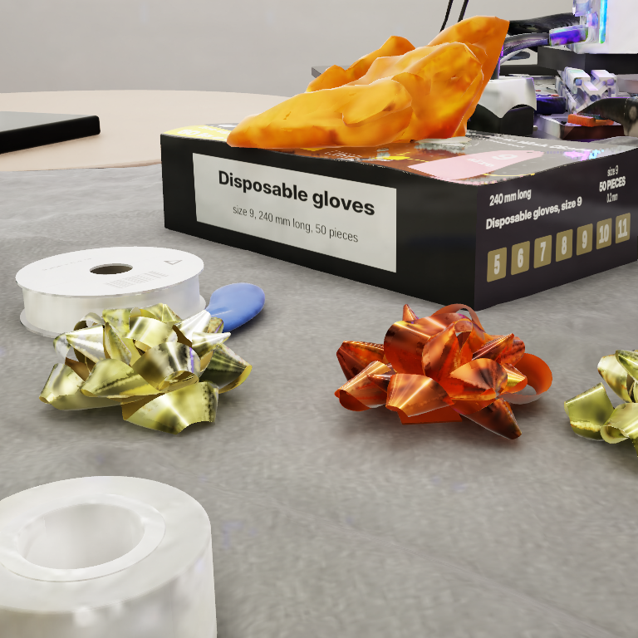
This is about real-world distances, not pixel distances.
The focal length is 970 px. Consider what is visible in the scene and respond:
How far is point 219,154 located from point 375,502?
0.312m

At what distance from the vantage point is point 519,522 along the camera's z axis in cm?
25.9

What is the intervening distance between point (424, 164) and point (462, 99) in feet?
0.238

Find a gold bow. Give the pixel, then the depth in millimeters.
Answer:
(128, 370), 313 millimeters

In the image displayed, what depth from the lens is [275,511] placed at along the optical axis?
258 mm

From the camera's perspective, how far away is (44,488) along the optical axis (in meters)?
0.223

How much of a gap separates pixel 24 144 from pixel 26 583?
95.9 centimetres

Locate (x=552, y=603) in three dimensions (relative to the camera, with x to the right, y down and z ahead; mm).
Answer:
(54, 66, 225)

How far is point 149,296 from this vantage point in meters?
0.406

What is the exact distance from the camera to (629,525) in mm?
257

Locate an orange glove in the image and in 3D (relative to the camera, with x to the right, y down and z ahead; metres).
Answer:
[389, 79], at (0.036, -0.124, 0.502)

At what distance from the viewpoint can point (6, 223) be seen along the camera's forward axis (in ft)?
2.022

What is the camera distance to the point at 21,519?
0.209 metres

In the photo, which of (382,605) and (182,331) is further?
(182,331)

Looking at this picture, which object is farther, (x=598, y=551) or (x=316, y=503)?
(x=316, y=503)

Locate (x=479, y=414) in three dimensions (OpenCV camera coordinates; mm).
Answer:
(49, 29, 297)

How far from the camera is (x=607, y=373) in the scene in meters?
0.317

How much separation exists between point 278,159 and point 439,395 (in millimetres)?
238

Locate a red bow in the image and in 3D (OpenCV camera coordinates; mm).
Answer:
[416,362], at (32, 14, 316)

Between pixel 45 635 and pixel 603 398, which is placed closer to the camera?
pixel 45 635
